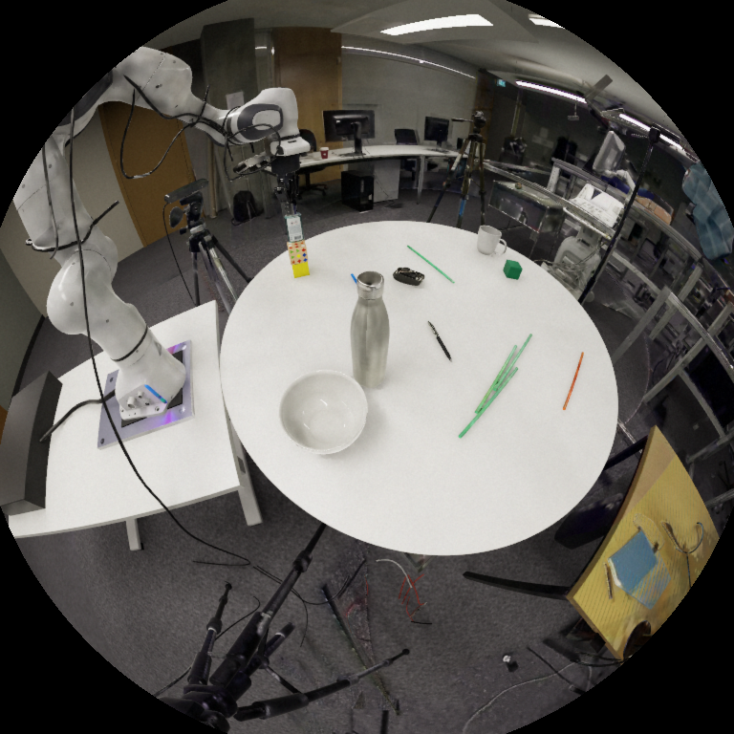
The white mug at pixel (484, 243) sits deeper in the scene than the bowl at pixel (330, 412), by 35.7 centimetres.
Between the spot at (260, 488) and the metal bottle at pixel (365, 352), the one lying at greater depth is the spot at (260, 488).
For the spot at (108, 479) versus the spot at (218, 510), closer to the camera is the spot at (108, 479).
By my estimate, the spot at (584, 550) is 83.2 centimetres from the camera.
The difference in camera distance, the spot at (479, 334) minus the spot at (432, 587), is -18.0 centimetres.
